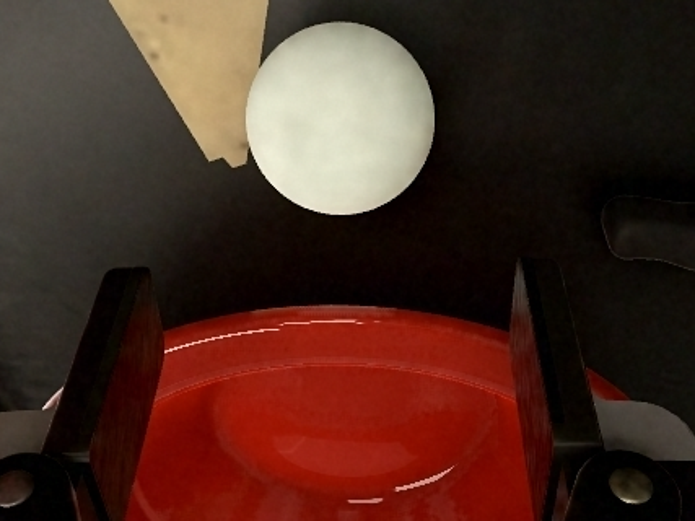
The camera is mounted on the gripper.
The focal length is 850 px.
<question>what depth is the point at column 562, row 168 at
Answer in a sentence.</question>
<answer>The range from the camera to the point at column 562, row 168 is 21.1 centimetres.</answer>
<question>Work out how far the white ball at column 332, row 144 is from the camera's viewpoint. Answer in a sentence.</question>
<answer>Seen from the camera, the white ball at column 332, row 144 lies at a depth of 16.1 centimetres.</answer>
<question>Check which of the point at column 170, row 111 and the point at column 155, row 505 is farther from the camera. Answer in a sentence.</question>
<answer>Of the point at column 170, row 111 and the point at column 155, row 505, the one with the larger depth is the point at column 155, row 505.</answer>
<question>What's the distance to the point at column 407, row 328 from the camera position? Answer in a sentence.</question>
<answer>Along the camera's viewing axis, the point at column 407, row 328 is 17.8 centimetres out.</answer>
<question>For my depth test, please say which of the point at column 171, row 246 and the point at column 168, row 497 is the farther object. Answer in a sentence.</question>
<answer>Seen from the camera, of the point at column 171, row 246 and the point at column 168, row 497 the further one is the point at column 168, row 497.</answer>
